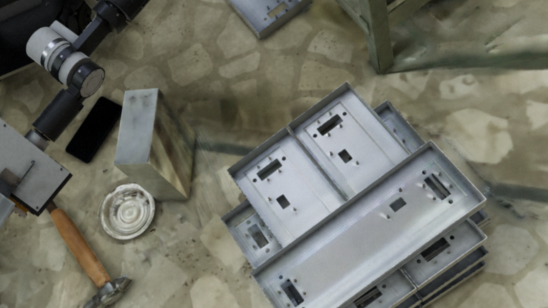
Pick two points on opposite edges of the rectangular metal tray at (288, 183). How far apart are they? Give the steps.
Physical size ≈ 13.9 cm
Endpoints: (254, 209), (315, 164)
Size in the image = √((315 - 254)² + (209 - 164)²) = 76 px
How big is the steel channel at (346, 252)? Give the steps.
Physical size ≈ 38.6 cm
Endpoints: (272, 307), (460, 170)
Size in the image = √((460 - 272)² + (307 - 170)²) = 233 px
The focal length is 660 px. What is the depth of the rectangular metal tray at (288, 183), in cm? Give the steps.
Depth = focal length × physical size / size in the image = 660 × 13.9 / 76 = 120.7 cm
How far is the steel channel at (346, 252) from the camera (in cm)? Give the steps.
Depth = focal length × physical size / size in the image = 660 × 38.6 / 233 = 109.3 cm
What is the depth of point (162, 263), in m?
1.363
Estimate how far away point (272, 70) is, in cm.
143.3
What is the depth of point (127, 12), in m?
1.014
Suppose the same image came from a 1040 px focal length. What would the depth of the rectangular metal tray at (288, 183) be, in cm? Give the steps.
Depth = focal length × physical size / size in the image = 1040 × 13.9 / 76 = 190.2 cm
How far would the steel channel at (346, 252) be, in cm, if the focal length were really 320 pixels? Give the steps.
Depth = focal length × physical size / size in the image = 320 × 38.6 / 233 = 53.0 cm
